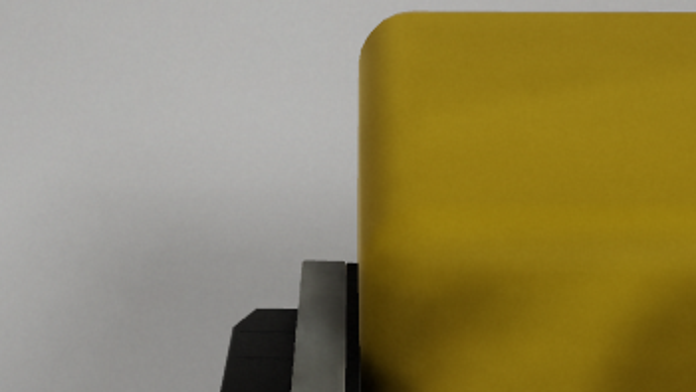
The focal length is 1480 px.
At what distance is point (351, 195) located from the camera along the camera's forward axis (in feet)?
0.93

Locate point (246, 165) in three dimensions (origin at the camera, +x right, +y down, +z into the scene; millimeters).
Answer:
(-19, -6, 280)

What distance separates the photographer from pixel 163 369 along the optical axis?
11.90 inches

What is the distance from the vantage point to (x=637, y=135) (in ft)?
0.47

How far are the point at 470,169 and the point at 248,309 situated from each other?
0.16 meters

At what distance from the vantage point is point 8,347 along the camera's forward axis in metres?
0.30

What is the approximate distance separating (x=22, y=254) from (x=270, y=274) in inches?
1.89

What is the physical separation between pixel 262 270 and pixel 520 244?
6.52 inches

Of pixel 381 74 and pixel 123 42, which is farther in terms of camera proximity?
pixel 123 42

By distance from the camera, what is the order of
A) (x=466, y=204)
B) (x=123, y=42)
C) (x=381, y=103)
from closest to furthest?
(x=466, y=204) → (x=381, y=103) → (x=123, y=42)

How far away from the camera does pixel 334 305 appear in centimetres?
14.8

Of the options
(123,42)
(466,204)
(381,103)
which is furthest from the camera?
(123,42)

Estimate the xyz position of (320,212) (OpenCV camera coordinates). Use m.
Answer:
(-0.005, 0.003, 0.286)

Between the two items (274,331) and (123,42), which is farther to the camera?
(123,42)

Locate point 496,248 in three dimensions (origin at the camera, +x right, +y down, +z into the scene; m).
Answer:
(0.013, 0.005, 0.129)

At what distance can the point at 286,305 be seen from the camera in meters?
0.30

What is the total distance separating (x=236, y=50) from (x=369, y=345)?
0.460ft

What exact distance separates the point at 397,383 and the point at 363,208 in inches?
0.65

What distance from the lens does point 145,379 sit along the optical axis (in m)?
0.30

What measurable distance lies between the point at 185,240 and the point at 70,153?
0.03m

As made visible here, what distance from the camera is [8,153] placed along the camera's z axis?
27.7 centimetres

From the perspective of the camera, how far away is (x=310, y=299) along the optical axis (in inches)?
5.86
